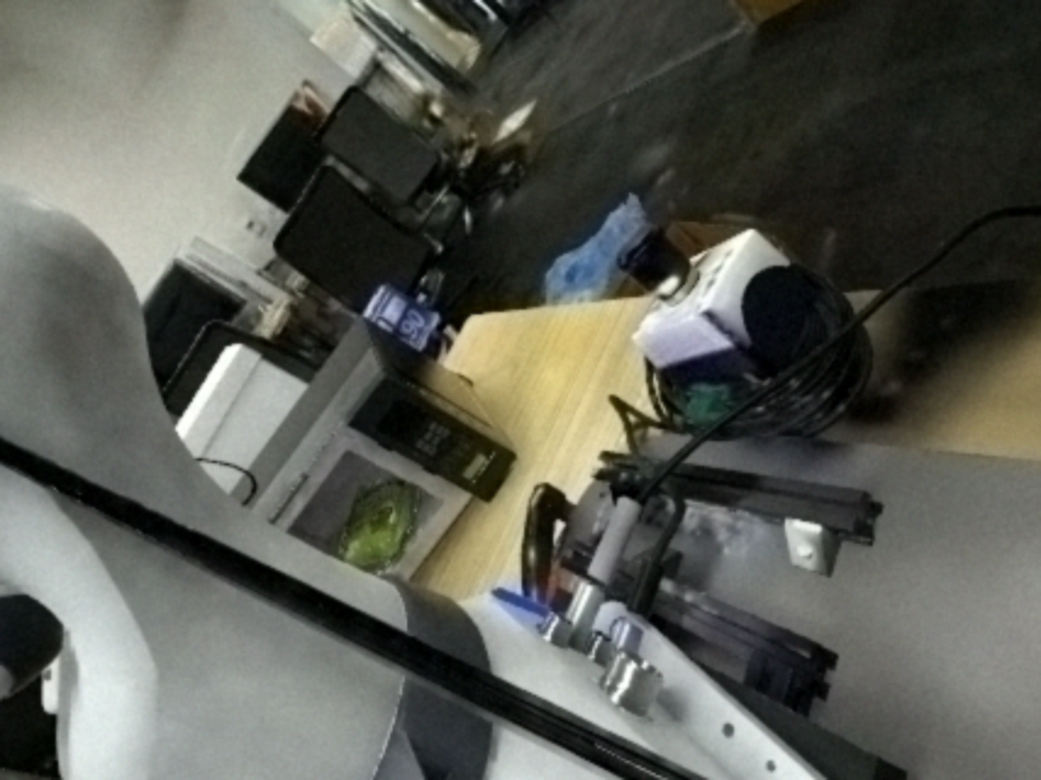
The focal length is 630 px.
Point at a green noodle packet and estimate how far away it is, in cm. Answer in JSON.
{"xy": [391, 503], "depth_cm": 97.3}
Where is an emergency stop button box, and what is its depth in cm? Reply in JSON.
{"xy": [703, 330], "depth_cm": 37.1}
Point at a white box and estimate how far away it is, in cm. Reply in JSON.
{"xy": [213, 403], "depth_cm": 138.5}
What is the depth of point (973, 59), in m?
1.573
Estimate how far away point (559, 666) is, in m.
0.272
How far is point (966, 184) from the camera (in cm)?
139.9
